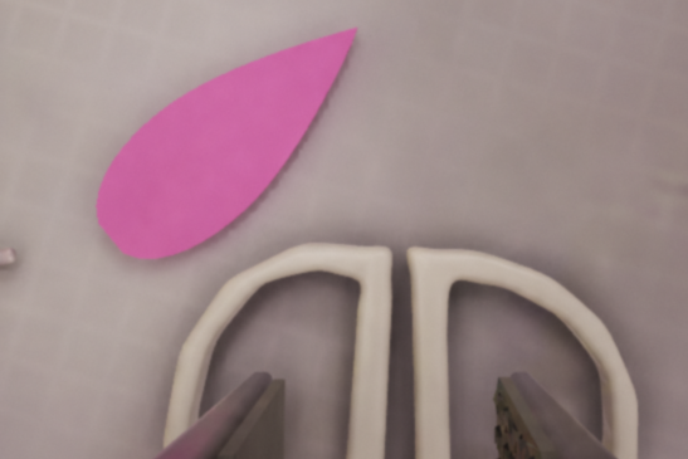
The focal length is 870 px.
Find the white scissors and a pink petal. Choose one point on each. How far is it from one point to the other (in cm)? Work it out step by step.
White scissors: at (430, 384), depth ≈ 16.2 cm
Pink petal: at (195, 164), depth ≈ 17.4 cm
Difference across the image ≈ 6.2 cm
Depth difference = 17.4 − 16.2 = 1.2 cm
Distance = √(difference across the image² + depth difference²) = √(6.2² + 1.2²) = 6.3 cm
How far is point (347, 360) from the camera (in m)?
0.174
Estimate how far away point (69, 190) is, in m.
0.177
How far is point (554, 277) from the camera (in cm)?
17.5
